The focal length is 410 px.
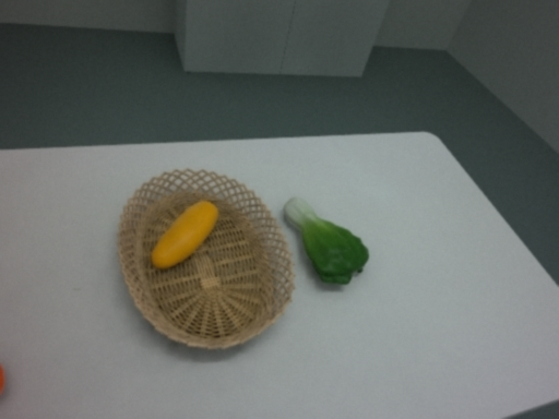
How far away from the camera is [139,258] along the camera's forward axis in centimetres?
58.3

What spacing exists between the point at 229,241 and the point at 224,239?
0.010 metres

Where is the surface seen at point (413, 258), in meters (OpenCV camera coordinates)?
(0.234, 0.085, 0.714)

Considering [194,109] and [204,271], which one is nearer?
[204,271]

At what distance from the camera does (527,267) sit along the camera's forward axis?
2.476ft

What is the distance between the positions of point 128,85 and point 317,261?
6.403ft

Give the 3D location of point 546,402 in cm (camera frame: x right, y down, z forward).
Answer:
(37.7, 27.2, 57.6)

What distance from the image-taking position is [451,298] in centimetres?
66.9

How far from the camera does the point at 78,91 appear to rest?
2074 millimetres

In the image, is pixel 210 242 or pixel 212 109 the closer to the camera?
pixel 210 242

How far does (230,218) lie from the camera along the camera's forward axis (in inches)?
26.68

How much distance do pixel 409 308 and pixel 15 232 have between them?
0.601 m

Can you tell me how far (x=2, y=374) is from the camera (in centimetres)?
43.7

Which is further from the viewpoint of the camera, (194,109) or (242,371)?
(194,109)

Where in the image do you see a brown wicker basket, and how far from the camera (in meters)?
(221, 298), 0.576 meters

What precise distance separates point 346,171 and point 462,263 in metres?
0.280

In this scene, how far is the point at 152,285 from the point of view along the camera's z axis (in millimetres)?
568

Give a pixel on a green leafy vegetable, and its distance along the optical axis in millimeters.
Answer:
[322, 236], 633 millimeters

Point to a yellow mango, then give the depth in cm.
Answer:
[178,236], 57.8 cm

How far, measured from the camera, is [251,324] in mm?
549
